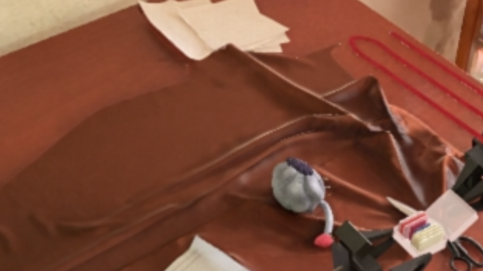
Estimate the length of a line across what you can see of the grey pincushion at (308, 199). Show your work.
Real size ≈ 6.3 cm
Endpoints: (295, 211), (324, 186)
Size in the image = √((324 − 295)² + (211 − 186)²) = 38 px
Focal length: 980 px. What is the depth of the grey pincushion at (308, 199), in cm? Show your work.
Distance = focal length × real size / size in the image = 980 × 6.3 / 38 = 162.5 cm
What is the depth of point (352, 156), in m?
1.694
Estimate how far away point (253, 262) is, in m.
1.487
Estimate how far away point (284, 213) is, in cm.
157.2
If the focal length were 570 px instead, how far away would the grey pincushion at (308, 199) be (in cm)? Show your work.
Distance = focal length × real size / size in the image = 570 × 6.3 / 38 = 94.5 cm
